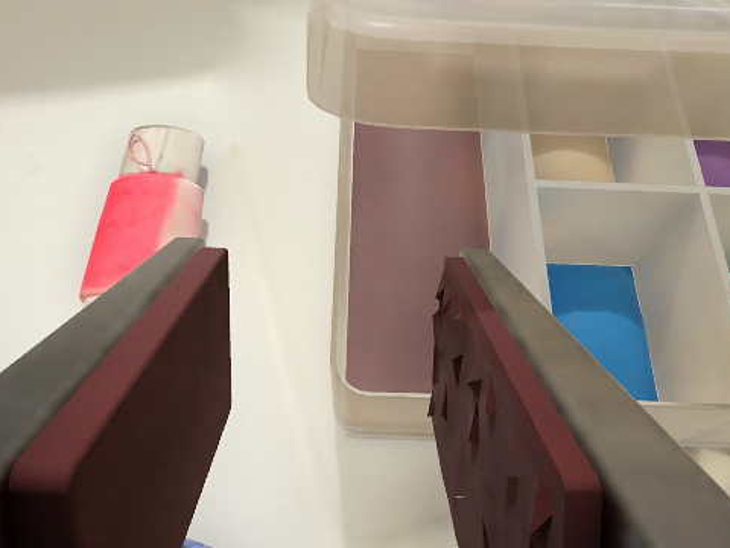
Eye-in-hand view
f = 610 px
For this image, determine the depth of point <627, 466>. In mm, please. 32 millimetres
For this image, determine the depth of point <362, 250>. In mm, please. 132 millimetres
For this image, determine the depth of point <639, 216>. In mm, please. 121 millimetres
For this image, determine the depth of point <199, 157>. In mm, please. 142 millimetres
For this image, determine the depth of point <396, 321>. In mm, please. 122 millimetres
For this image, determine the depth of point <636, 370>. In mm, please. 119 millimetres
